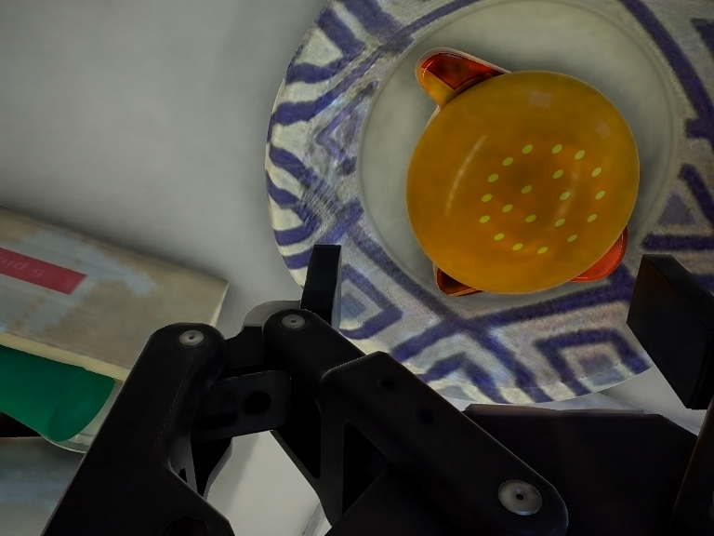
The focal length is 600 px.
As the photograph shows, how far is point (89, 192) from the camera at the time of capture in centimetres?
21.3

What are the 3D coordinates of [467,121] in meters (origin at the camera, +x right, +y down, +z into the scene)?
(0.031, -0.042, 0.172)

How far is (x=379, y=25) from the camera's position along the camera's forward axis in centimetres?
15.5

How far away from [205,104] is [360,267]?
0.241 ft

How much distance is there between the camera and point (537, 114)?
168mm

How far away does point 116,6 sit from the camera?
0.606 ft

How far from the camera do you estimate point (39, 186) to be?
21.2 centimetres

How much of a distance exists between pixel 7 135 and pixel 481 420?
188 mm

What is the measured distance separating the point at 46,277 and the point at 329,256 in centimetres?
9.9

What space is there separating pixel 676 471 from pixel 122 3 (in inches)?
7.41

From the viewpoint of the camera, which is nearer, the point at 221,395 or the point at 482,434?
the point at 482,434

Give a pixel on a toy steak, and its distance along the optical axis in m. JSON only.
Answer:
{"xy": [456, 77], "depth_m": 0.177}

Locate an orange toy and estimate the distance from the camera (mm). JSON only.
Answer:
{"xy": [492, 221], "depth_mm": 178}

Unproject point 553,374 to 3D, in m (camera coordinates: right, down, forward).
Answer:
(0.065, 0.035, 0.200)

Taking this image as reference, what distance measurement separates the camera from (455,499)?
74 mm

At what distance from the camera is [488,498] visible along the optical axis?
73 mm

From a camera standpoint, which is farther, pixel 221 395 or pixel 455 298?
pixel 455 298

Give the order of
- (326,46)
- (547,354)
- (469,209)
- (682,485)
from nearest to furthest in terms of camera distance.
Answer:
1. (682,485)
2. (326,46)
3. (469,209)
4. (547,354)

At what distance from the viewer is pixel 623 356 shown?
194 millimetres
